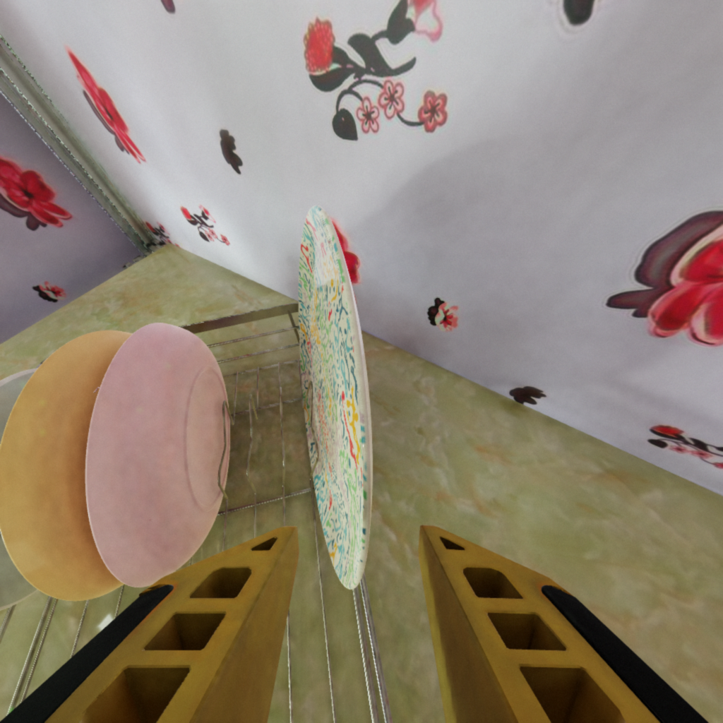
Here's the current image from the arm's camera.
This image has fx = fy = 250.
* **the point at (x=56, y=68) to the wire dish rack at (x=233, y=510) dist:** 66.6cm
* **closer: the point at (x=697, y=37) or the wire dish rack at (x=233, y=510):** the point at (x=697, y=37)
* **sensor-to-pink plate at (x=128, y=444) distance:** 13.4cm
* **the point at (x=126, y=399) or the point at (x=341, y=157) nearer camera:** the point at (x=126, y=399)
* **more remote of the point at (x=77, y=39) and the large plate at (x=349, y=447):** the point at (x=77, y=39)
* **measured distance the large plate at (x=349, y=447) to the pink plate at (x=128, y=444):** 11.8cm
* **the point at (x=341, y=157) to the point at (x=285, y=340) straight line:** 26.1cm
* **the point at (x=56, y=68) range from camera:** 36.7cm
